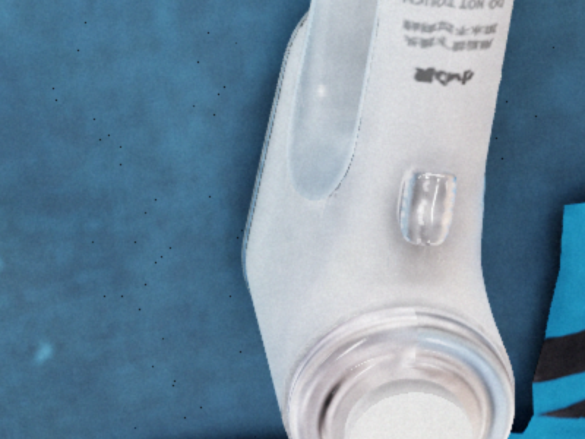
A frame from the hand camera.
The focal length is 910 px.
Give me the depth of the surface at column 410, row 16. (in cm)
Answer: 19.5
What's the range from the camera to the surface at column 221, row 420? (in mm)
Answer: 342
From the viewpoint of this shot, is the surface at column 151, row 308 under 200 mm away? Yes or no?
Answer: No
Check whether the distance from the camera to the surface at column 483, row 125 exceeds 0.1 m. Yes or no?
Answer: Yes
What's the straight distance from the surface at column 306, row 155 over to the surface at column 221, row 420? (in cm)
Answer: 13.4
